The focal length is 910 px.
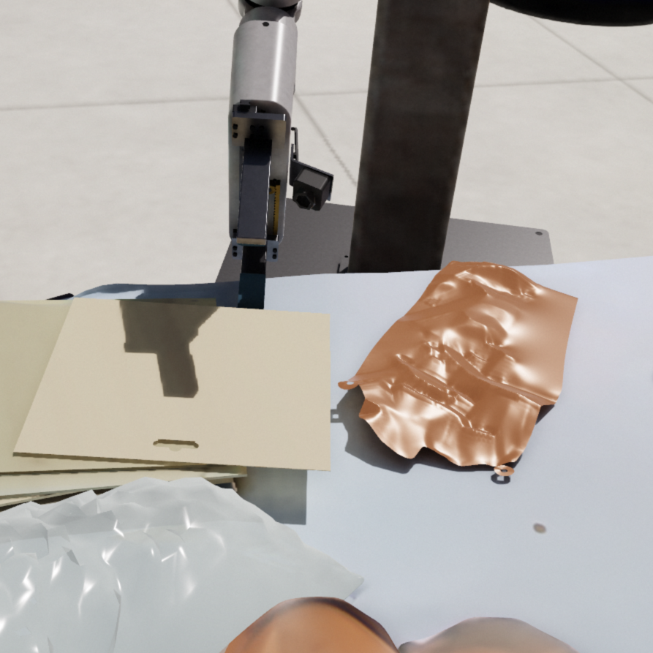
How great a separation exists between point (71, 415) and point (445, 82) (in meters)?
0.812

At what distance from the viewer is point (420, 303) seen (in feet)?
2.466

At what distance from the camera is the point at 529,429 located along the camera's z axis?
2.042 feet

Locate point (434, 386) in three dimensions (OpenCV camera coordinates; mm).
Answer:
(76, 42, 641)

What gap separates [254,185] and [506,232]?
1144 mm

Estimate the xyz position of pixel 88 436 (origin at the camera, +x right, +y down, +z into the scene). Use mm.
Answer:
(-147, 68, 557)

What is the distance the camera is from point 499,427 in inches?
24.49

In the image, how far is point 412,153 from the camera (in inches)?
50.33

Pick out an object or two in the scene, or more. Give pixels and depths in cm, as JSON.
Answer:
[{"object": "crumpled copper-brown sheet", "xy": [474, 409], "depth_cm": 63.6}, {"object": "beige sheet", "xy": [242, 407], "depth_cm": 59.1}]

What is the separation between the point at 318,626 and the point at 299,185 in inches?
13.76

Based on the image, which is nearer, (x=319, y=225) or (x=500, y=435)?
(x=500, y=435)

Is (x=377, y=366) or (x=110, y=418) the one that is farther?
(x=377, y=366)

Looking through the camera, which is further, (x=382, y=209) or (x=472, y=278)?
(x=382, y=209)

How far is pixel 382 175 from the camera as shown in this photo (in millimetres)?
1302

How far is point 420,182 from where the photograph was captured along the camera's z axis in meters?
1.302

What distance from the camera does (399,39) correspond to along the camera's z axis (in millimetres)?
1189

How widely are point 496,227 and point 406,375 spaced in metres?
1.114

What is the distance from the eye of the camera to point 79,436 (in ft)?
1.827
